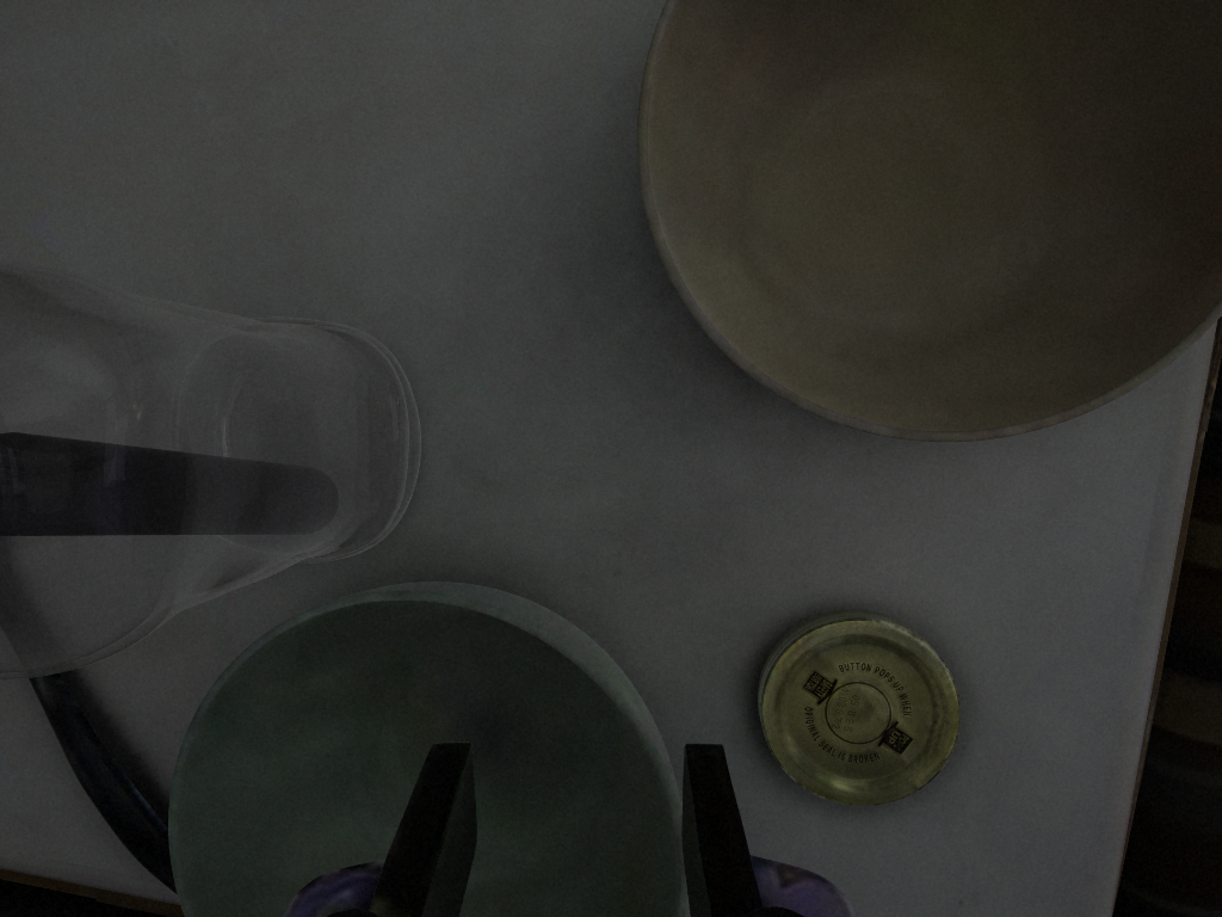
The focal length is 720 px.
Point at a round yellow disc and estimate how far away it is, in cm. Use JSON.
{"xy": [895, 708], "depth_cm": 24.2}
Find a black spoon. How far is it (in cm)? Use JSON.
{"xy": [72, 728], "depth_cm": 27.7}
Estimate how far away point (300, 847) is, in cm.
24.4
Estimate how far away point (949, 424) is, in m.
0.184
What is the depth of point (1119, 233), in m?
0.203
